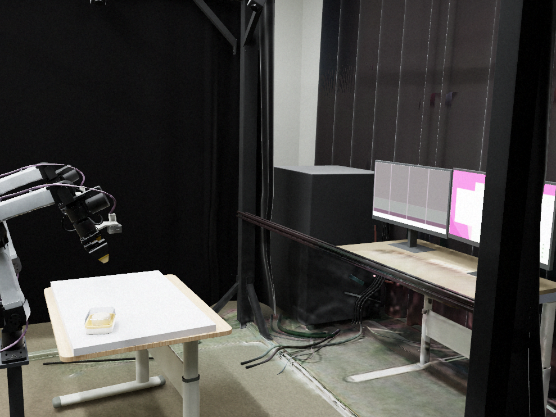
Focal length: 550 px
[request] Tell me how far into the scene pixel <491, 397> sits, measured from the camera. Use cm.
[reply] 171
[request] Report the point-to-point distance between pixel <491, 397> and pixel <502, 184>. Use cm.
[reply] 66
[request] Of pixel <90, 281> and pixel <41, 304>, which sits deeper in the scene?
[reply] pixel <41, 304>
[request] Please give distance of pixel <125, 318> from pixel <251, 7>. Use cm.
[reply] 178
[request] Based on this photo, what's the distance between pixel <267, 118> and pixel <41, 304>, in cm?
[reply] 174
